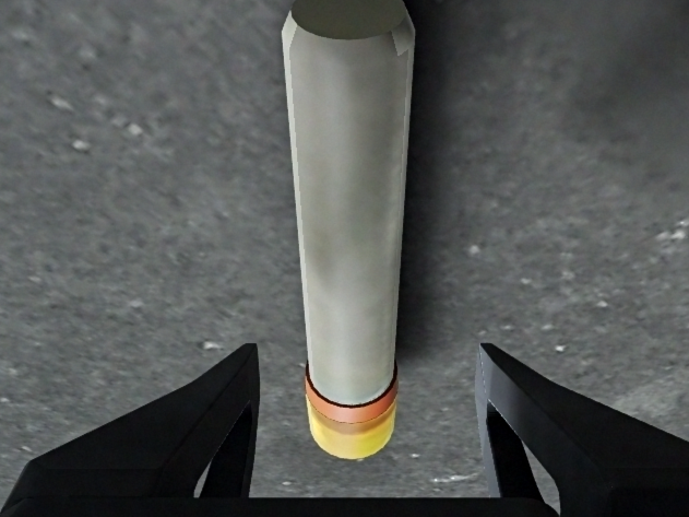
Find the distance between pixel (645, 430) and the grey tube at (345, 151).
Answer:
About 0.075 metres.
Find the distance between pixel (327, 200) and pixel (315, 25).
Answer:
About 0.038 metres.
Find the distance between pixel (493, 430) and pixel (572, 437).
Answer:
About 0.052 metres.
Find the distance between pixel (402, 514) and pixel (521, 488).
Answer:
About 0.068 metres.
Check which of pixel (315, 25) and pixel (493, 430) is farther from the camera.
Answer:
Pixel (493, 430).
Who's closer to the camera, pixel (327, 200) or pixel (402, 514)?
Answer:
Pixel (402, 514).
